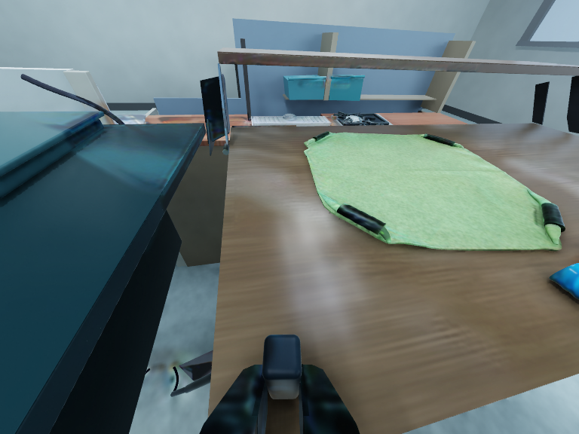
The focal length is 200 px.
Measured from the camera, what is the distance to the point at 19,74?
18.60 inches

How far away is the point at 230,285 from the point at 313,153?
25.5 centimetres

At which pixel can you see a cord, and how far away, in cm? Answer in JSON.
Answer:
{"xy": [27, 77], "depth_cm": 31.8}

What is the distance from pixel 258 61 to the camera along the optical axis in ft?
1.065

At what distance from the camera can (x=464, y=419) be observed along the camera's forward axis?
0.634 meters

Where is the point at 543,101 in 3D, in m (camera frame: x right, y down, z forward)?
(0.673, -0.307, 0.523)

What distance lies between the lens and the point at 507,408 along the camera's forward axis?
0.657 m

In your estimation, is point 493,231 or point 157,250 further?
point 157,250

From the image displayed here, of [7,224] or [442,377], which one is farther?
[7,224]

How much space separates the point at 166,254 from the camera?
377 millimetres

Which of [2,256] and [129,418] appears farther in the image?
[129,418]

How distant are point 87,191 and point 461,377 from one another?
0.361 metres

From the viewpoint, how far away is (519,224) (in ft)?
0.715

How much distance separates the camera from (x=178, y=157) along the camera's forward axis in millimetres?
285

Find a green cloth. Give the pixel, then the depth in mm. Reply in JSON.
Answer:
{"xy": [387, 206], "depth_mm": 233}

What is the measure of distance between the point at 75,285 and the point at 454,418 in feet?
3.397

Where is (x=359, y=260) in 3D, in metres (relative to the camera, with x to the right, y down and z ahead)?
(0.063, 0.039, 0.177)

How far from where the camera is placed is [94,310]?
0.128 metres

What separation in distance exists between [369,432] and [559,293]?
7.68 inches
